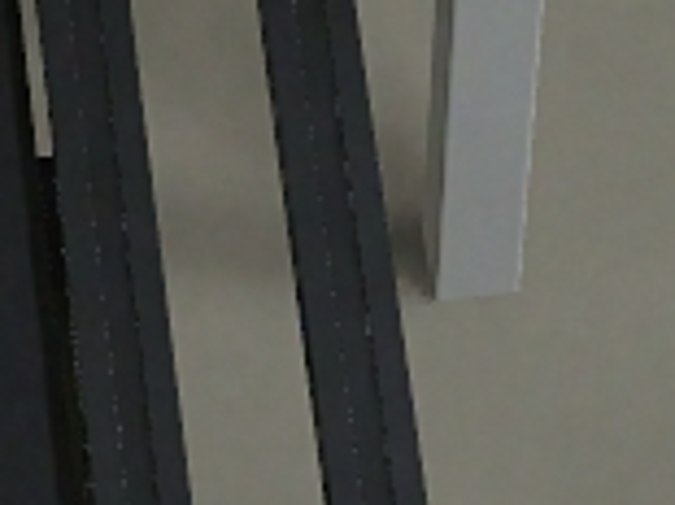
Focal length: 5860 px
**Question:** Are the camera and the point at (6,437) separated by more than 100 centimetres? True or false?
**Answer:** True

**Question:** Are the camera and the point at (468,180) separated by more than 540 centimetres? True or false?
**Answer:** False

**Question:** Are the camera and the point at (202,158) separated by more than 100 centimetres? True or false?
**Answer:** True

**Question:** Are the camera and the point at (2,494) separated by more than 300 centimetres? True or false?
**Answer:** False

